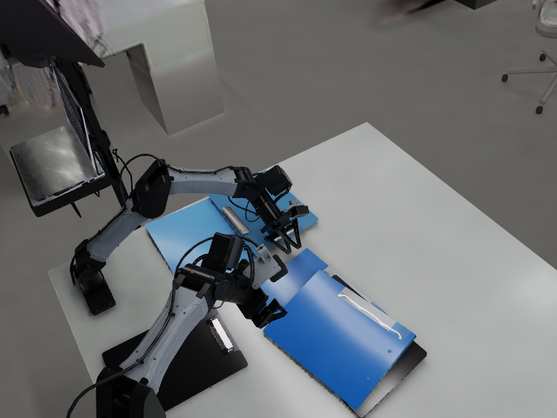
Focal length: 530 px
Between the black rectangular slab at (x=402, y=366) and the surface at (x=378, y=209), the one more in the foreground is the black rectangular slab at (x=402, y=366).
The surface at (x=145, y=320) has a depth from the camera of 1.42 metres.
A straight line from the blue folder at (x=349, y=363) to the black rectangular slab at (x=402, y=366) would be 0.12 metres long.
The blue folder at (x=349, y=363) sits 1.26 metres from the camera.
